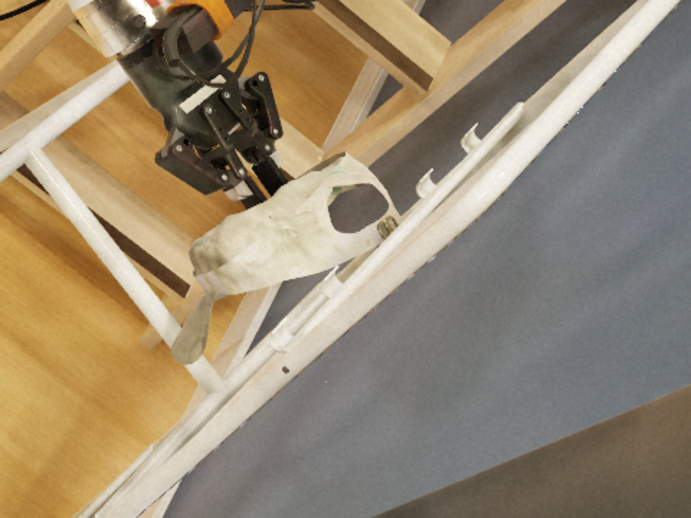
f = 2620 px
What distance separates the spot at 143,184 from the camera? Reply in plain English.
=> I'd say 12.0 feet.
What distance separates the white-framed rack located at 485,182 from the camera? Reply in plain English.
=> I'd say 5.9 feet.
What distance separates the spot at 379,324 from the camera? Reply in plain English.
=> I'd say 10.5 feet.
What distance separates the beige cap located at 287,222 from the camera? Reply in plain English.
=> I'd say 6.9 feet.
